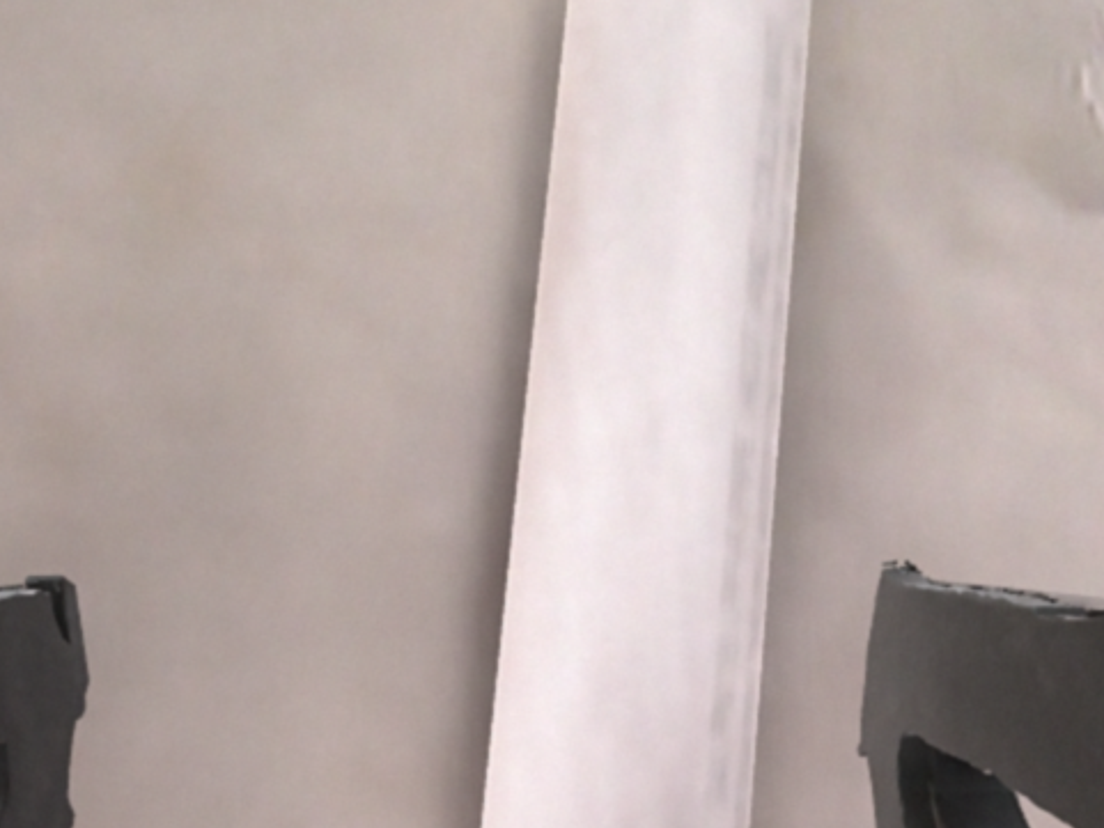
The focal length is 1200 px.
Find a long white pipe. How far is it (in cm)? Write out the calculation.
Location: (609, 654)
Opposite edges: (509, 565), (766, 585)
Apparent size = √((766 − 509)² + (585 − 565)²) = 258 px
Real size ≈ 3.0 cm
Distance from the camera = focal length × real size / apparent size = 1200 × 3.0 / 258 = 14.0 cm
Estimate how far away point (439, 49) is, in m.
0.17
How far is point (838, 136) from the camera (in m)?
0.17
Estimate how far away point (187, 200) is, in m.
0.16
